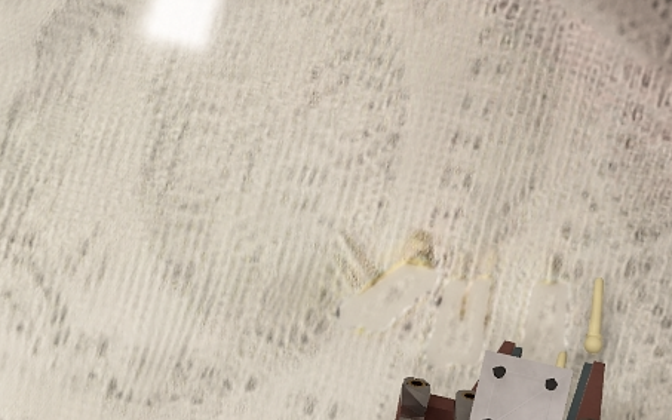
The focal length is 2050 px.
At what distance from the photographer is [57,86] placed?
2.769 ft

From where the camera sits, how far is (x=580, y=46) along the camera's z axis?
0.820 m

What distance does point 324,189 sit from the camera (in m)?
0.819

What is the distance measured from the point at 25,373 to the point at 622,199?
0.244m

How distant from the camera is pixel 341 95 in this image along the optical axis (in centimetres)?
82.8

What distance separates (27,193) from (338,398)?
6.02 inches

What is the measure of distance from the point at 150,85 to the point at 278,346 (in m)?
0.122

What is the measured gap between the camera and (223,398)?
0.803 metres

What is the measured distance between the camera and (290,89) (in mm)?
831

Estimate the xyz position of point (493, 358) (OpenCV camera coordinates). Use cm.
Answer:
(4.7, 4.5, 61.6)

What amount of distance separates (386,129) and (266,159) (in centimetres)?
5.0

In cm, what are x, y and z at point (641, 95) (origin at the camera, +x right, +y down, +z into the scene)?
(12.2, -4.6, 81.2)

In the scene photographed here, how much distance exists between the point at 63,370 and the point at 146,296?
0.141 feet

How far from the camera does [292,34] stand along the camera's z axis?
0.837 meters

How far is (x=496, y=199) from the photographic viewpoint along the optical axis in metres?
0.809

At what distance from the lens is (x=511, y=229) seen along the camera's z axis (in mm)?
806

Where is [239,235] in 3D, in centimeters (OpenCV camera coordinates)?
(-3.8, 1.0, 81.9)
